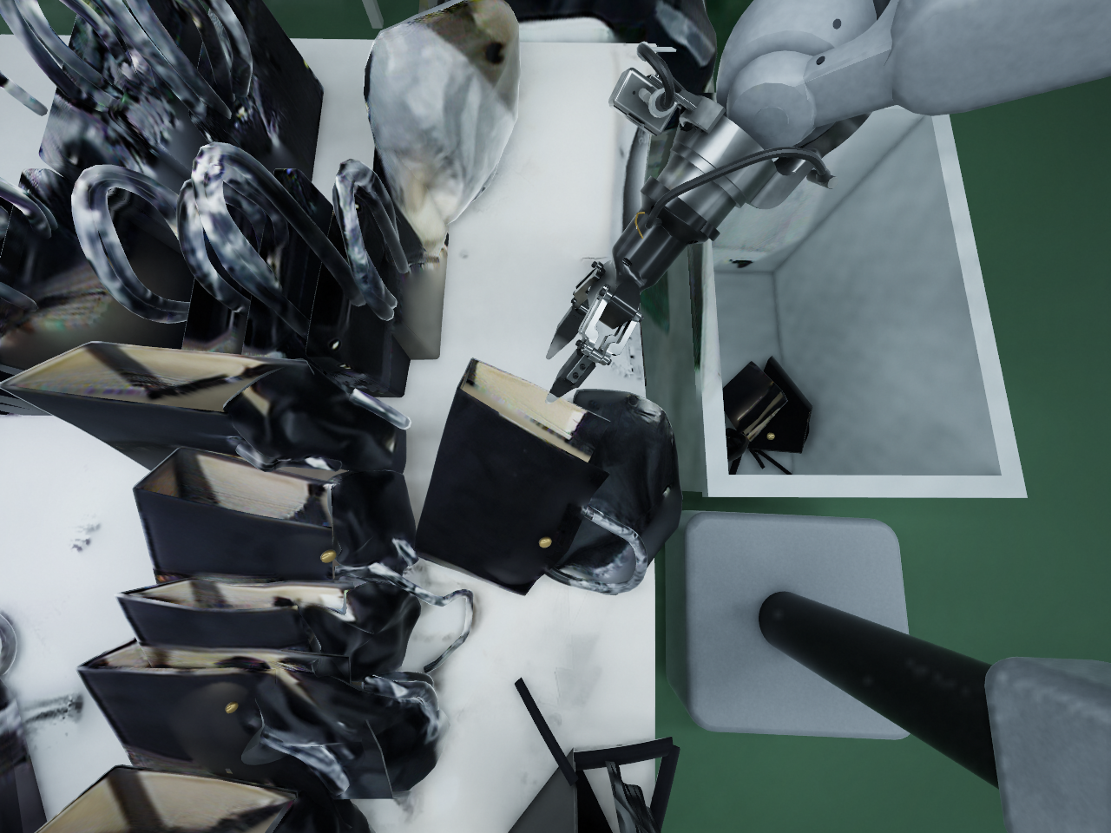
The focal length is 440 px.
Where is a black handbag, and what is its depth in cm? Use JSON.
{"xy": [502, 526], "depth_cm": 48.7}
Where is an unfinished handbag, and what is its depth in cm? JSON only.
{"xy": [203, 638], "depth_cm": 43.9}
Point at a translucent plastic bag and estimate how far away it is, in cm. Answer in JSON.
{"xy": [437, 108], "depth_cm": 54.6}
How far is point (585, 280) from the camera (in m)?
0.420
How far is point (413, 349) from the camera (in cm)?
60.4
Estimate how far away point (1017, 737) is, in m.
0.433
